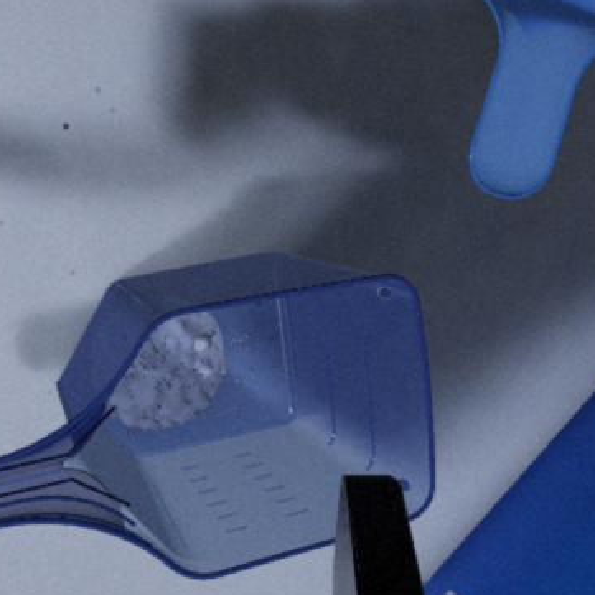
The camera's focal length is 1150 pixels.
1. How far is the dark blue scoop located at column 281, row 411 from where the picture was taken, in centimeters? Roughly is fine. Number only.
34
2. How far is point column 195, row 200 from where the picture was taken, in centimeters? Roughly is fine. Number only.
32
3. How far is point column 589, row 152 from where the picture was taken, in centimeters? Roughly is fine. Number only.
36
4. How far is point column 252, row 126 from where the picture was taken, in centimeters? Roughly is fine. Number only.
32
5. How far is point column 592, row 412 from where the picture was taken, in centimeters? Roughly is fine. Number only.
37
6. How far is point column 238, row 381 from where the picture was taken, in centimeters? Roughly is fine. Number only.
33
